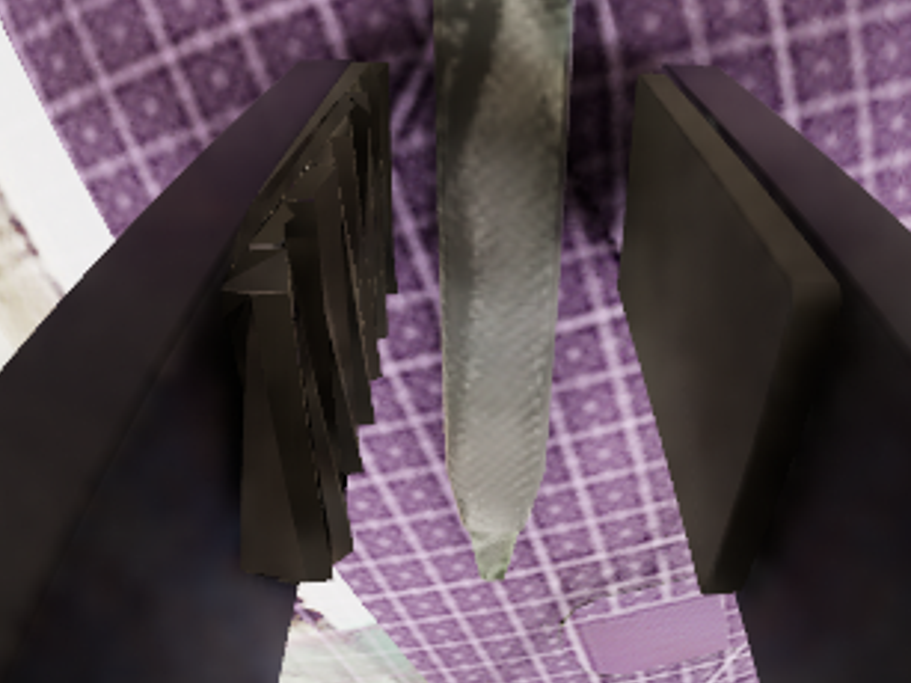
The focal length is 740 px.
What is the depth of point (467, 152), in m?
0.077
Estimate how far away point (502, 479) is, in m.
0.100
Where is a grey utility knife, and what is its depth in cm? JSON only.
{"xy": [502, 322], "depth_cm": 8.7}
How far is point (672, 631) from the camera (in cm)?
13.5
